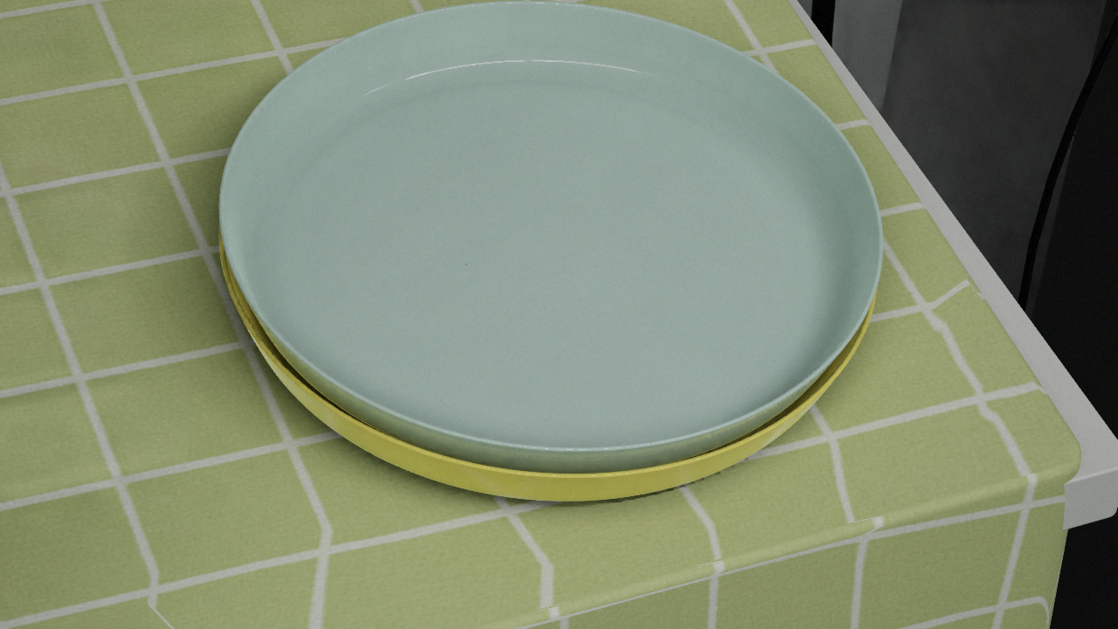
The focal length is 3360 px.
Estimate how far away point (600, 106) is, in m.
0.993
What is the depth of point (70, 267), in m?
0.946
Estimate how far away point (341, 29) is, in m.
1.031
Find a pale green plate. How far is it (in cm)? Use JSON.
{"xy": [570, 167], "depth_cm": 97.2}
